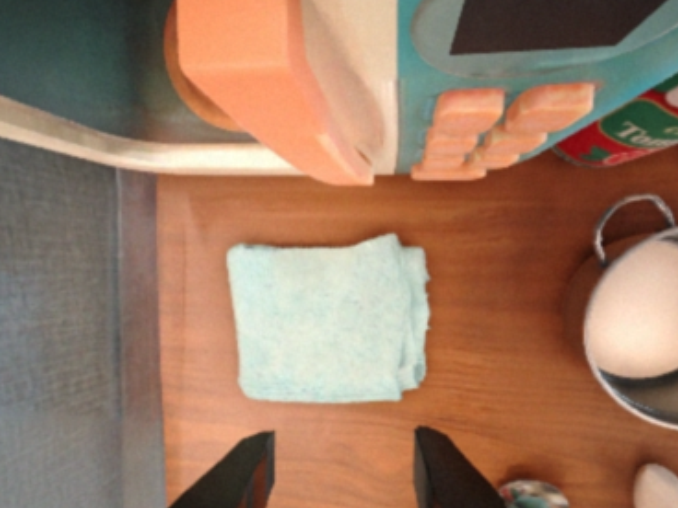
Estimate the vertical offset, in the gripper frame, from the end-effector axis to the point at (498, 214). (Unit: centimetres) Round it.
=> You'd move 10 cm up.
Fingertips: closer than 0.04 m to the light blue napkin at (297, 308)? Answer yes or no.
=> No
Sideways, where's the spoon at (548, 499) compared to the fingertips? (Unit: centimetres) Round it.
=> Roughly 12 cm right for the spoon at (548, 499).
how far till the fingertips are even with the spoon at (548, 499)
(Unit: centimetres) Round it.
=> Approx. 6 cm.
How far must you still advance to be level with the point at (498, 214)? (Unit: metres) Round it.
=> Close to 0.07 m.
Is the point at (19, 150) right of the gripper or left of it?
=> Pretty sure it's left.
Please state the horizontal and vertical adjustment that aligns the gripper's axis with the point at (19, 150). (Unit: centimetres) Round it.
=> You'd move 21 cm left and 14 cm up.
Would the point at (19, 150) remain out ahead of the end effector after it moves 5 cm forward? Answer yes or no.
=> Yes
